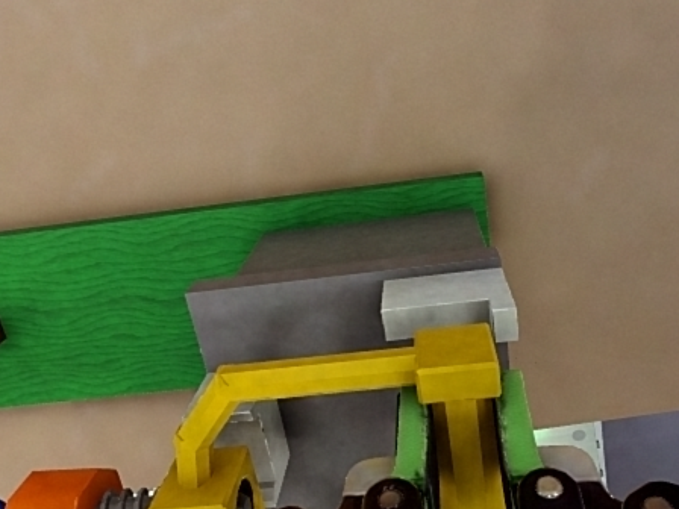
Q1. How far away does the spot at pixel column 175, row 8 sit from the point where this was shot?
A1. 263 millimetres

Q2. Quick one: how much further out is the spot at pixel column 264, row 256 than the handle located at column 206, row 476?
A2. 92 millimetres

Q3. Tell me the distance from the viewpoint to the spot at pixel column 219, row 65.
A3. 270 millimetres

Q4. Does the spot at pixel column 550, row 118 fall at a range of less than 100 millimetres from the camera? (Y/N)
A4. N

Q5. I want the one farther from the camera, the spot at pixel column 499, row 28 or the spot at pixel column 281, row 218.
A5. The spot at pixel column 281, row 218

